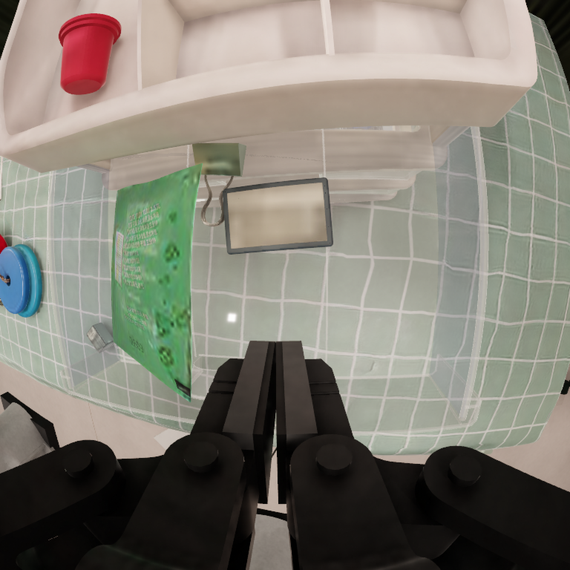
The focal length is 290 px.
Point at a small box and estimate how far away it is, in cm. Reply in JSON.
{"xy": [286, 217], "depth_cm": 13.4}
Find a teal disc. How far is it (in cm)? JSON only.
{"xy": [28, 251], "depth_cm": 32.0}
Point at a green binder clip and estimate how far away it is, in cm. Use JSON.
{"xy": [222, 165], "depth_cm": 14.1}
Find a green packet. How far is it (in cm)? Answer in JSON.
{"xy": [152, 214], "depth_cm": 12.2}
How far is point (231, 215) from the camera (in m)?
0.137
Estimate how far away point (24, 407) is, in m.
0.382
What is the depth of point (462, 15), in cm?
6.6
